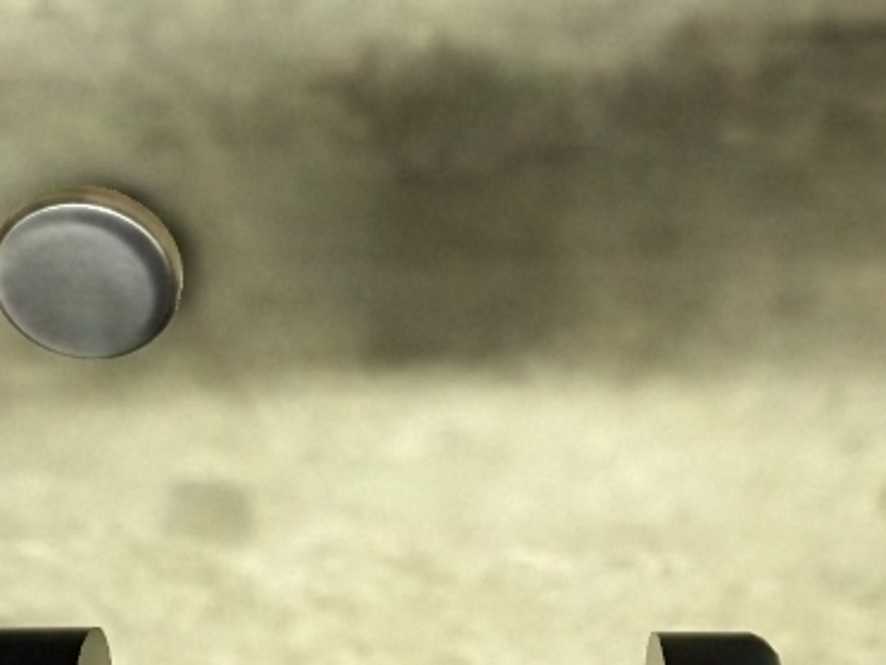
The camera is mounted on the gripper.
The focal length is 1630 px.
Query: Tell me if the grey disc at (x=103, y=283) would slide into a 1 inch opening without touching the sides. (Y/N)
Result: Y.
